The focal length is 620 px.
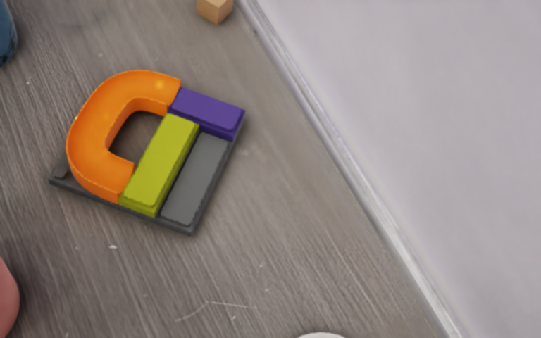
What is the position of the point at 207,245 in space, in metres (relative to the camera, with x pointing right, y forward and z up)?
(-0.052, 0.510, -0.063)

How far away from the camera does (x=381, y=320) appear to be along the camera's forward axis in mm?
498

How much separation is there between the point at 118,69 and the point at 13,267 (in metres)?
0.213

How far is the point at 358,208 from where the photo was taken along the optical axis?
0.550 meters

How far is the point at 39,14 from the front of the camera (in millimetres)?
614

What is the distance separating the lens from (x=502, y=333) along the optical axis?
0.481 meters

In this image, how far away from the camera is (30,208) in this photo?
505 millimetres

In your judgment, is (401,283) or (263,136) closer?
(401,283)

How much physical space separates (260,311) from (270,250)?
54 millimetres

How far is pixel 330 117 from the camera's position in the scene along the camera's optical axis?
62.7 cm

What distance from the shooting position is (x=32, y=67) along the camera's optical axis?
1.898 feet

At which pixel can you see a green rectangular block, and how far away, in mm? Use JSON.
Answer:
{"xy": [160, 167], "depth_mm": 514}

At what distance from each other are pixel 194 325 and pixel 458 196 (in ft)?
0.741

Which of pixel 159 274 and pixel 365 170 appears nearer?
pixel 159 274

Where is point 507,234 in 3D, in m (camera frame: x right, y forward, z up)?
(0.168, 0.438, -0.047)

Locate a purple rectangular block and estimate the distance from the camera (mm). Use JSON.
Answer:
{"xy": [209, 114], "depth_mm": 549}

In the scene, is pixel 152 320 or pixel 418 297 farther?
pixel 418 297

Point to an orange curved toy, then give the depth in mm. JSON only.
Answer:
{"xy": [103, 105], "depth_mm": 545}

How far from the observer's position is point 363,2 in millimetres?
508

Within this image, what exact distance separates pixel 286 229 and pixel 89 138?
18.6 cm
